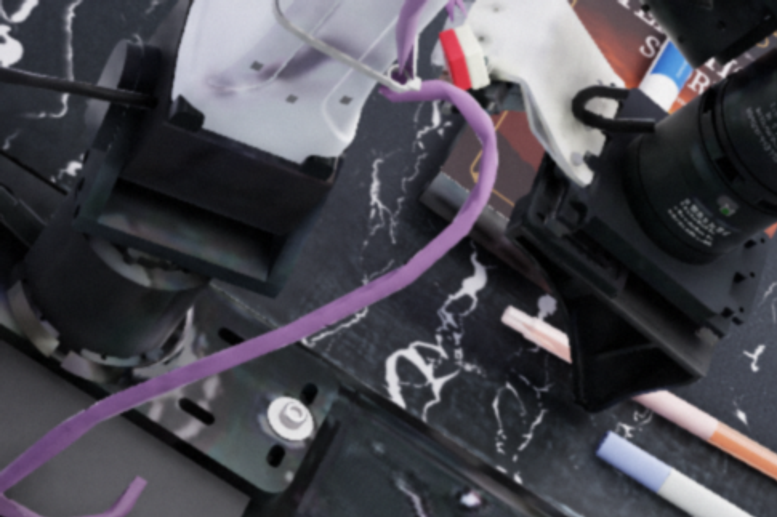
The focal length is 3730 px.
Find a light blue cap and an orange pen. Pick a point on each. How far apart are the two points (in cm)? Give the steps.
Light blue cap: pixel (635, 464), depth ≈ 153.2 cm
Orange pen: pixel (766, 463), depth ≈ 156.8 cm
Offset across the image ≈ 5.6 cm
Depth offset = 156.8 − 153.2 = 3.6 cm
Straight-line distance = √(offset across the image² + depth offset²) = √(5.6² + 3.6²) = 6.7 cm
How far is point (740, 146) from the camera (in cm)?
140.2
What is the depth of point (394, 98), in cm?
127.1
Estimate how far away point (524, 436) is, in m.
1.52
